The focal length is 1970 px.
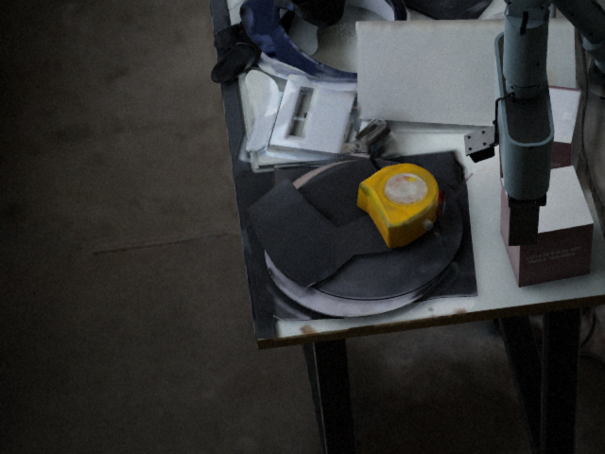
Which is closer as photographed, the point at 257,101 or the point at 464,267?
the point at 464,267

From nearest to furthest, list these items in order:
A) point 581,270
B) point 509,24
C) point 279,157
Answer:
point 509,24 → point 581,270 → point 279,157

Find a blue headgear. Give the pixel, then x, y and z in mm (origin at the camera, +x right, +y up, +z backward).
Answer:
(276, 45), at (-33, 228, -2482)

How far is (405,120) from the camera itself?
2.40 m

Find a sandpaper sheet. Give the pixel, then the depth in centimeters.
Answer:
(292,250), 227.4 centimeters

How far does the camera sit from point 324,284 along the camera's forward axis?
88.46 inches

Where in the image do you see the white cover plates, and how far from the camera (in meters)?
(264, 92), 2.448 meters

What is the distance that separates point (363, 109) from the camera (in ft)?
7.90

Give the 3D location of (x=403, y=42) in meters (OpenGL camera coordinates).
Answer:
(0.123, 0.225, -2.400)

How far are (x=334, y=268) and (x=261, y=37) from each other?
0.39 meters

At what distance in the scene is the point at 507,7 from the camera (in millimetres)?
1873

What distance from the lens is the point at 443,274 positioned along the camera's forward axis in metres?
2.26

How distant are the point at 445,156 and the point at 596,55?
1.607 feet

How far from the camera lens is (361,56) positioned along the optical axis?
240.5 cm

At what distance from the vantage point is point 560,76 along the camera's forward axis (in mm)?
2386

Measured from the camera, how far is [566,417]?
2.61 meters

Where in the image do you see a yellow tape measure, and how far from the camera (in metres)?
(402, 202), 2.258 metres

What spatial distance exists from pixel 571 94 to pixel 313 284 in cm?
37.9

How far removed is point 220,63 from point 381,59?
218 mm

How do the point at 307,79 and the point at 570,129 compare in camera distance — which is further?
the point at 307,79

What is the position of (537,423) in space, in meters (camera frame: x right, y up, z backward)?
(0.333, -0.278, -2.792)
